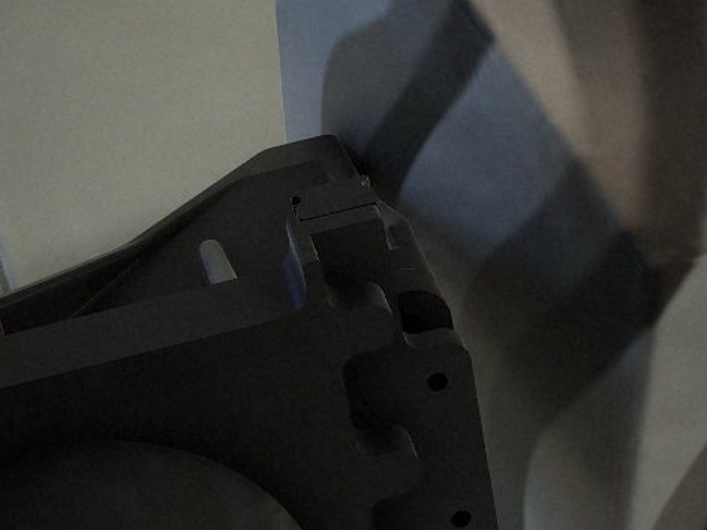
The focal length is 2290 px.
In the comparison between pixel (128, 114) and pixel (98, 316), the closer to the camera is pixel (98, 316).
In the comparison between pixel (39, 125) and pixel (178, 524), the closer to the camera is pixel (178, 524).
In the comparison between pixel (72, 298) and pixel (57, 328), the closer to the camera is pixel (57, 328).
